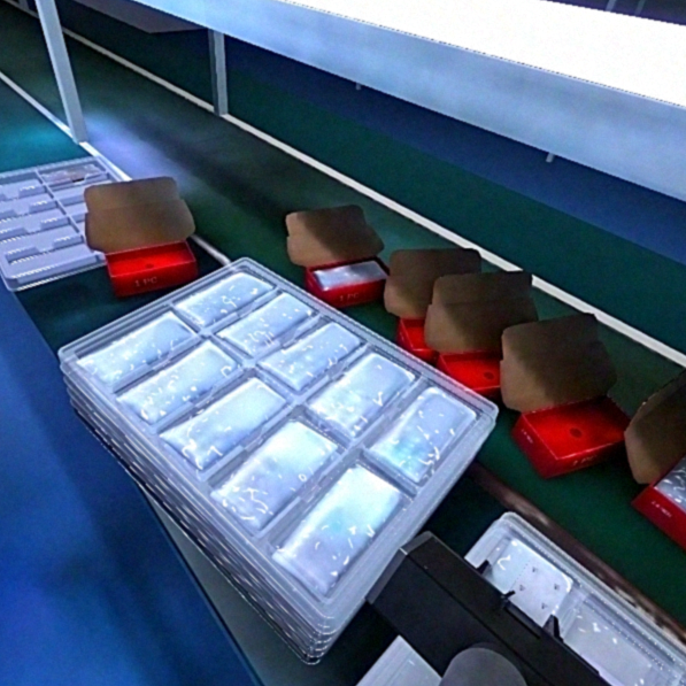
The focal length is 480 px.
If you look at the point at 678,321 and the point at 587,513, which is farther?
the point at 678,321

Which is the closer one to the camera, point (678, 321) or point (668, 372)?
point (668, 372)

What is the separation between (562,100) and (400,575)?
1.201 ft

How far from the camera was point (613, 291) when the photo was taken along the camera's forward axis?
0.930 m

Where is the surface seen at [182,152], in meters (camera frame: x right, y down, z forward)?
(-0.421, -0.498, 1.219)

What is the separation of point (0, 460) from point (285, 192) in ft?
3.505

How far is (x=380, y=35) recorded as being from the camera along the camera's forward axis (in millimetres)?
465

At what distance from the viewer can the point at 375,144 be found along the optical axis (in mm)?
1380

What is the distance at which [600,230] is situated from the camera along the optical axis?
43.71 inches

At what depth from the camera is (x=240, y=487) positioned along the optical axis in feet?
1.432

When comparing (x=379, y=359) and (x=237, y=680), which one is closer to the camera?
(x=379, y=359)

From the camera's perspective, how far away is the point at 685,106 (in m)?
0.328

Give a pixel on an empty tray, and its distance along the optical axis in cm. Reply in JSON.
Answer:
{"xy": [39, 223], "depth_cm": 89.9}

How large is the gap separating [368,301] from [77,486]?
0.973 metres

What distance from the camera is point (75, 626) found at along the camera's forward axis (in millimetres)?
1009

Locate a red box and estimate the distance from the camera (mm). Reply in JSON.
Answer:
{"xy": [678, 408], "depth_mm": 606}

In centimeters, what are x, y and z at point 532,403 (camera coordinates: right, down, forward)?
(23.9, 7.7, 62.6)

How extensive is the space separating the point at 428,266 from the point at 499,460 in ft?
1.027

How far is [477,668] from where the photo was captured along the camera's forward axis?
9.52 inches
